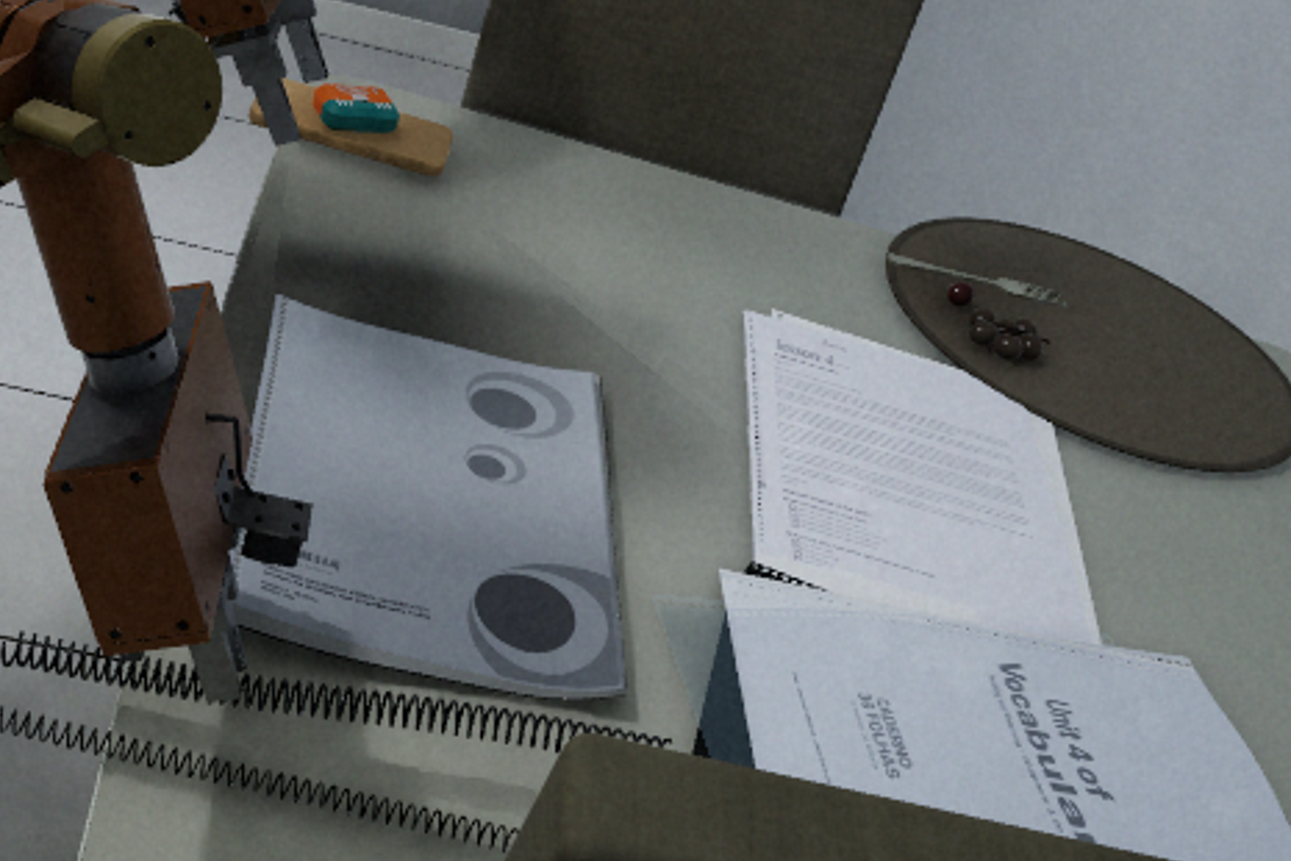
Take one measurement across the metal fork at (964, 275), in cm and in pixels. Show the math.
Actual size ≈ 15.4 cm
Edges: (885, 256), (1065, 301)
Size in pixels = sqrt((1065 - 885)^2 + (301 - 256)^2) = 186 px
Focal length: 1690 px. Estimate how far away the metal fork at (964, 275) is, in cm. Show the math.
Distance = focal length * actual size / size in pixels = 1690 * 15.4 / 186 = 139.9 cm
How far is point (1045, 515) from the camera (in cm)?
109.9
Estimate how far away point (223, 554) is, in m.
0.700
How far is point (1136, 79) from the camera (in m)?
1.981
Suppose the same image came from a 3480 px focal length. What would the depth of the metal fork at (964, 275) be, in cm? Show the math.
Distance = focal length * actual size / size in pixels = 3480 * 15.4 / 186 = 288.1 cm
